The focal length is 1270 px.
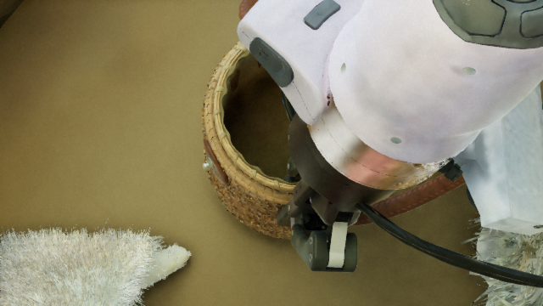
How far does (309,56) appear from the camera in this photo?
65.3 centimetres

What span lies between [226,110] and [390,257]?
16.4 cm

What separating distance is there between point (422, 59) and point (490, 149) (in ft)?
0.53

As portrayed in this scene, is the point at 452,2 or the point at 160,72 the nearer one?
the point at 452,2

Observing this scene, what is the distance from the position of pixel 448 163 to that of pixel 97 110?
392 millimetres

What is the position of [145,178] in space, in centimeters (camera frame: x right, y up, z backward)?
(-9.6, -1.9, -96.8)

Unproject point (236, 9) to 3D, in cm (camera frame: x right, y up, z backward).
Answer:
(-2.8, 11.3, -100.3)

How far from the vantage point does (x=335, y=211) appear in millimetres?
735

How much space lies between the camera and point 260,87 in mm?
953

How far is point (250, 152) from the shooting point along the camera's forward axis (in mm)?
939

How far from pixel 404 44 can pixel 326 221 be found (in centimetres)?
21.1

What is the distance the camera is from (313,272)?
94.3cm

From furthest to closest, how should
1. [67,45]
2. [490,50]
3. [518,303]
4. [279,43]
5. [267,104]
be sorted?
[67,45], [267,104], [518,303], [279,43], [490,50]

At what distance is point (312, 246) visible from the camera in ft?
2.46

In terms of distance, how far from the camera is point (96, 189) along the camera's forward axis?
3.183 feet

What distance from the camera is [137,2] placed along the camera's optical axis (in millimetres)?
1015

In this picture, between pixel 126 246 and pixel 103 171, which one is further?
pixel 103 171
